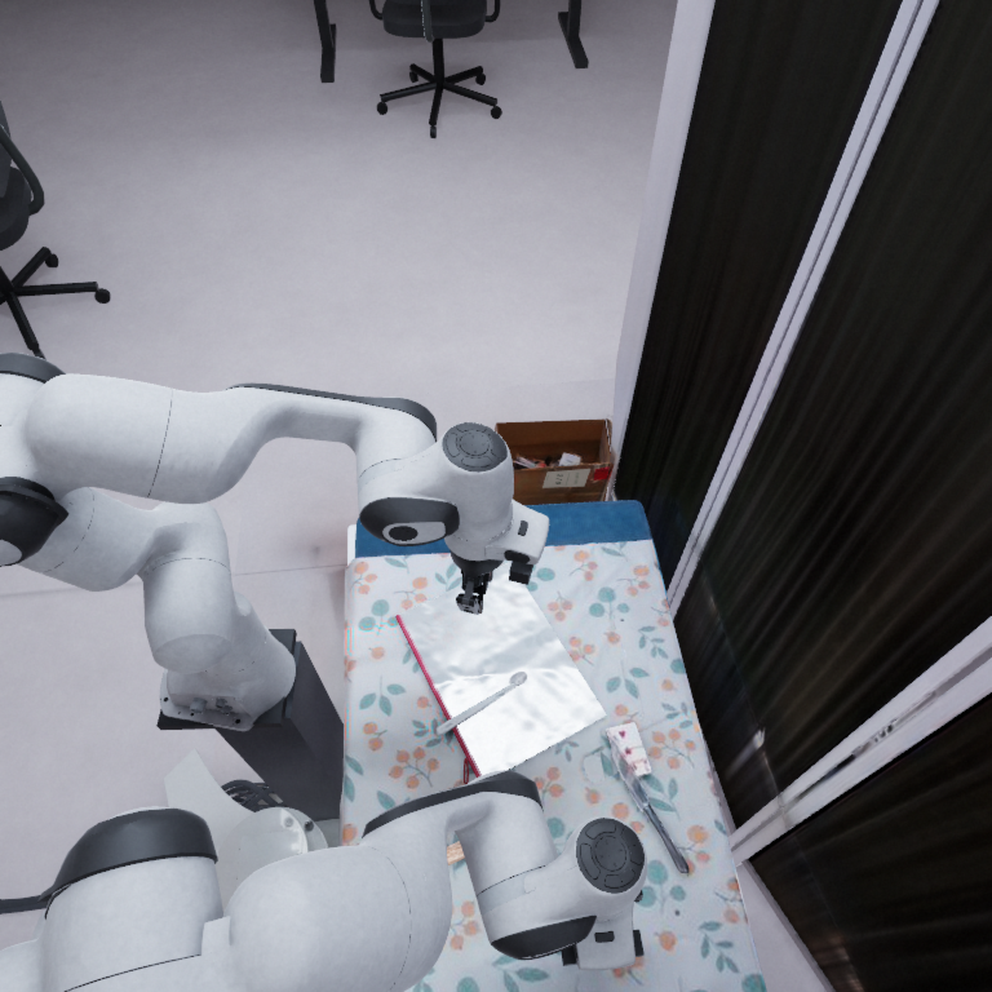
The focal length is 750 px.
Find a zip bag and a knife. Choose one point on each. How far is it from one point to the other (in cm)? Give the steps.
Zip bag: pixel (552, 700), depth ≈ 126.2 cm
Knife: pixel (615, 751), depth ≈ 120.0 cm
Offset in the image plane ≈ 11.6 cm
Depth offset = 126.2 - 120.0 = 6.2 cm
Distance = √(offset in the image plane² + depth offset²) = √(11.6² + 6.2²) = 13.2 cm
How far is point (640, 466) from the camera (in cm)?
198.4
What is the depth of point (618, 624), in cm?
134.7
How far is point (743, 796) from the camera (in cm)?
167.5
